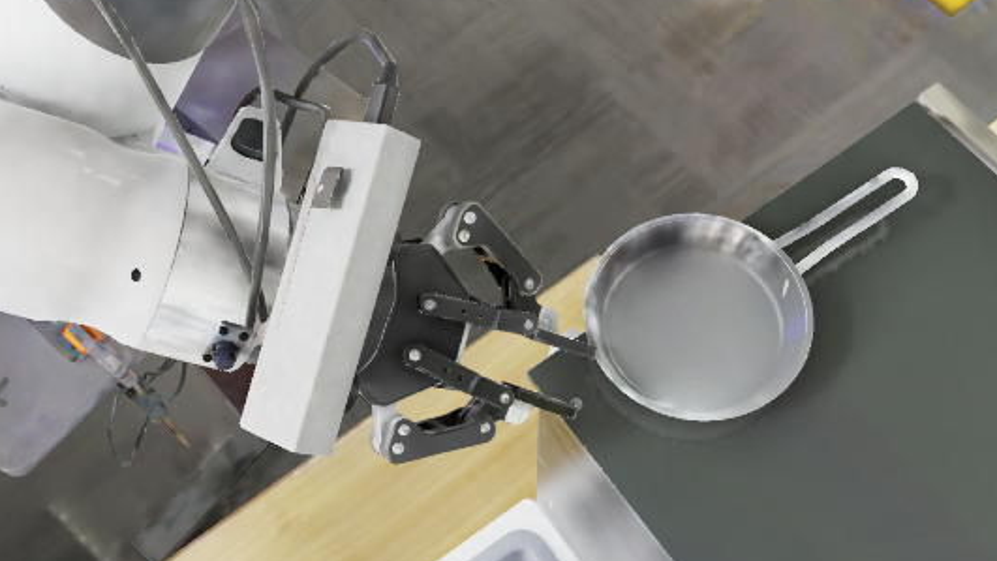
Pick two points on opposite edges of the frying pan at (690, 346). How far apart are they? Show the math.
Real span ≈ 10.1 cm
Edge pixels: (744, 225), (780, 393)
Span in the image = √((780 − 744)² + (393 − 225)²) = 172 px
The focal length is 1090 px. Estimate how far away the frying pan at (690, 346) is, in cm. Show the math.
Depth = focal length × real span ÷ span in the image = 1090 × 10.1 ÷ 172 = 64.0 cm
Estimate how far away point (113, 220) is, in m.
0.44
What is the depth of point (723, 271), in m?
0.64
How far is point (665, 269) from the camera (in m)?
0.64
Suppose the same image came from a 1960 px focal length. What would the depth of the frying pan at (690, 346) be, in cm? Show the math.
Depth = focal length × real span ÷ span in the image = 1960 × 10.1 ÷ 172 = 115.1 cm
